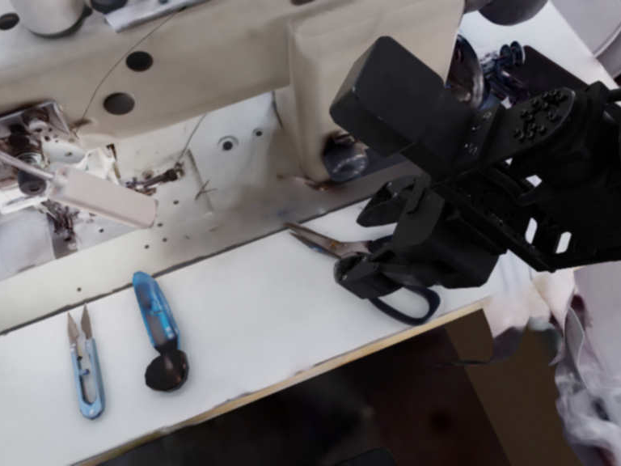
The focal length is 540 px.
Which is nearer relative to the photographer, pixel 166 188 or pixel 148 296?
pixel 148 296

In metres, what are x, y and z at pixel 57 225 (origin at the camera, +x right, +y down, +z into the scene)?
(-0.258, -0.008, 0.545)

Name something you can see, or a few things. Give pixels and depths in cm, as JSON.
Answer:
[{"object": "sewing machine dial", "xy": [339, 163], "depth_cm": 48.5}, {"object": "blue thread snips", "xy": [86, 408], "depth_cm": 46.6}, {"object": "sewing machine lamp", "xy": [95, 192], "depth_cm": 39.6}]

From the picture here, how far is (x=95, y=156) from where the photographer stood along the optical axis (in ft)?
1.502

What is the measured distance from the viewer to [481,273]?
346mm

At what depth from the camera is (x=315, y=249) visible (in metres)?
0.520

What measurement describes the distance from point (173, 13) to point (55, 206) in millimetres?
287

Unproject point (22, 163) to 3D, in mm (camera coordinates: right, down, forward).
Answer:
(-192, -46, 356)

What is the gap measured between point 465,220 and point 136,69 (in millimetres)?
244

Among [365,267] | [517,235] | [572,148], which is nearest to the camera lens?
[572,148]

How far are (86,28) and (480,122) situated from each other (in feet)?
0.831

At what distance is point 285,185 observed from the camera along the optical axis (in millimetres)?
556

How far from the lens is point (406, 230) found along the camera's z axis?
360 mm

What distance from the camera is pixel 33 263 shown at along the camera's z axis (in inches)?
21.08

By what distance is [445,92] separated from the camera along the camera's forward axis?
0.955 ft

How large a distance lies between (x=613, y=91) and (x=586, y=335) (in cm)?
41.7

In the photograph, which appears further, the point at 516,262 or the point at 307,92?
the point at 516,262

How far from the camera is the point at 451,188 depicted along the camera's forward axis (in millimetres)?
301
